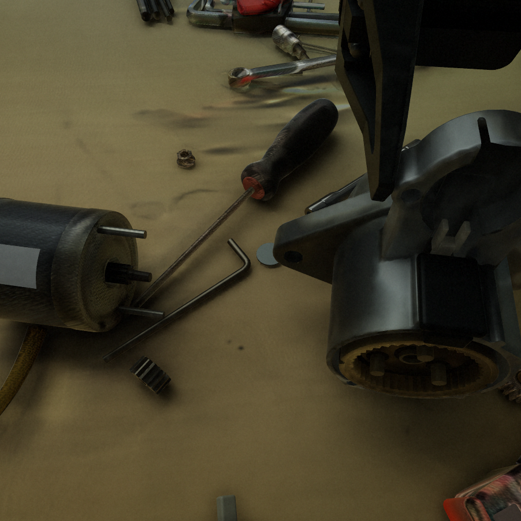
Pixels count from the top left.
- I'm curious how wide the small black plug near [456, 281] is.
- 2.1 cm
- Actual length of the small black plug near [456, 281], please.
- 3.3 cm
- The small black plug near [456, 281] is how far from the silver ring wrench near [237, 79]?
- 31.1 cm
